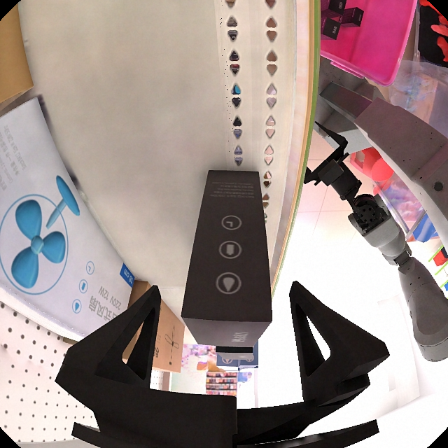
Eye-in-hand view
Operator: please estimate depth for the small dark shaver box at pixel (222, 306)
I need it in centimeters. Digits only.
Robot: 9.3
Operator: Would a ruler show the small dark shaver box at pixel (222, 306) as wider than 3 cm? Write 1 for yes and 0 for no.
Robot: 1
